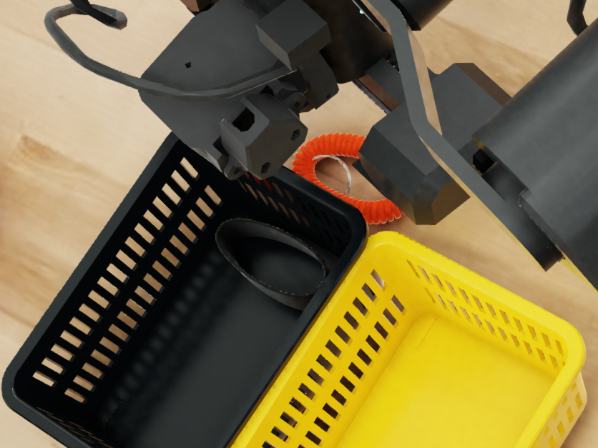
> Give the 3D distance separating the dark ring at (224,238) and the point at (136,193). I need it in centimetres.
5.2
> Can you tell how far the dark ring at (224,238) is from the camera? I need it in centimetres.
123.6
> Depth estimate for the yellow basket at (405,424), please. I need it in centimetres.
119.0
